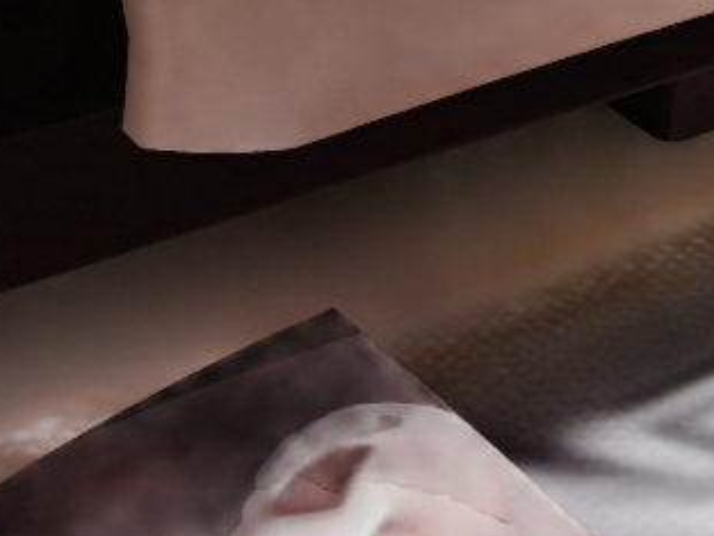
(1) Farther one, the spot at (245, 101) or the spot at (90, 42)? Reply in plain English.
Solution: Of the spot at (245, 101) and the spot at (90, 42), the one farther from the camera is the spot at (90, 42).
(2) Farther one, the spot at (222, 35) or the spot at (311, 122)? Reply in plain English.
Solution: Of the spot at (222, 35) and the spot at (311, 122), the one farther from the camera is the spot at (311, 122).
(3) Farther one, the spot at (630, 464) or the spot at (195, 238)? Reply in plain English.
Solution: Of the spot at (630, 464) and the spot at (195, 238), the one farther from the camera is the spot at (195, 238).
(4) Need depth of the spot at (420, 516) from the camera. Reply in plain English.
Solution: From the lens, the spot at (420, 516) is about 31.5 centimetres away.
